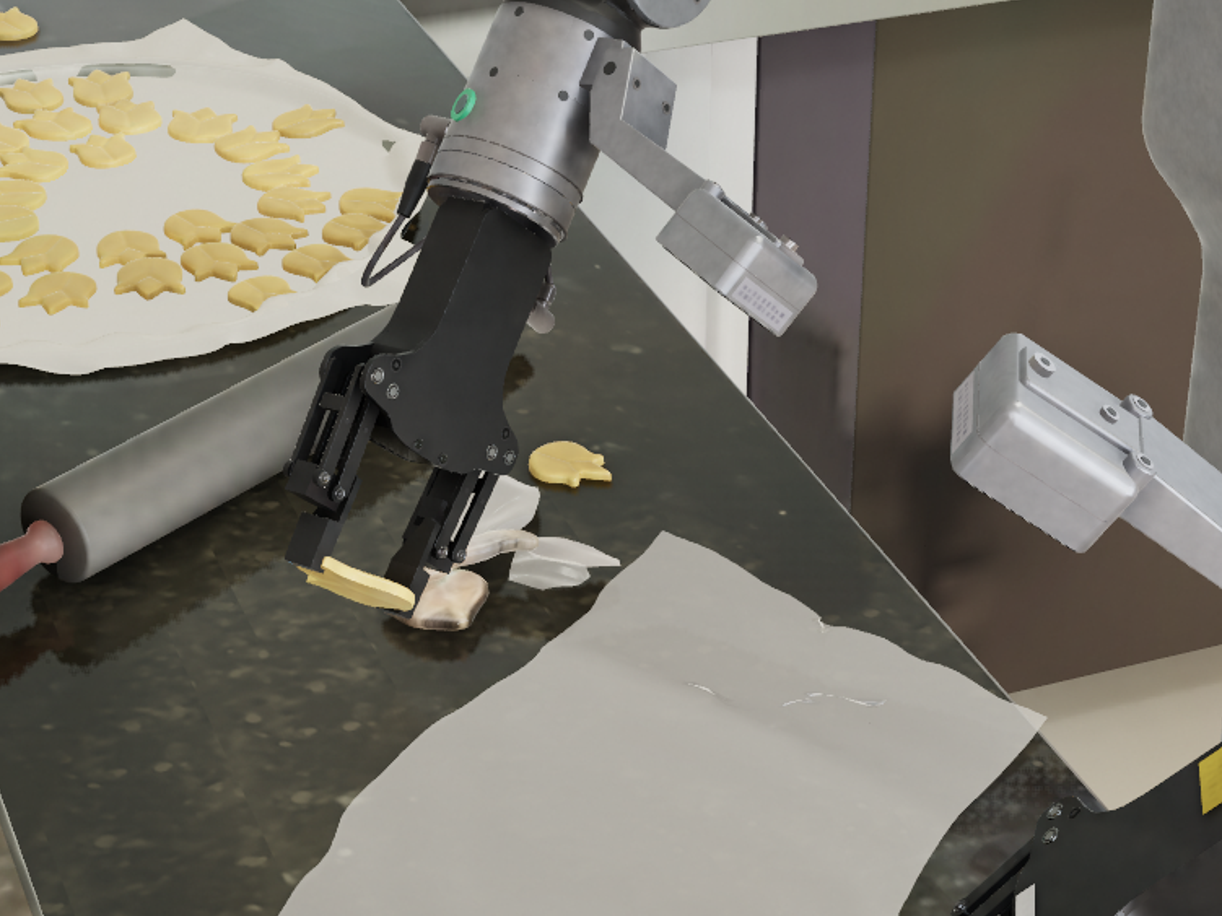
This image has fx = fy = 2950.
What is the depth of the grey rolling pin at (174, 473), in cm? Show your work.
Actual span ≈ 4.9 cm
Edge pixels: (151, 429), (198, 517)
Apparent span = √((198 − 151)² + (517 − 429)²) = 100 px
Depth = focal length × actual span ÷ apparent span = 2950 × 4.9 ÷ 100 = 144.6 cm
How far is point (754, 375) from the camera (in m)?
2.438
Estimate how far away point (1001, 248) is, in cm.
247.4
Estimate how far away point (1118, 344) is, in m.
2.575
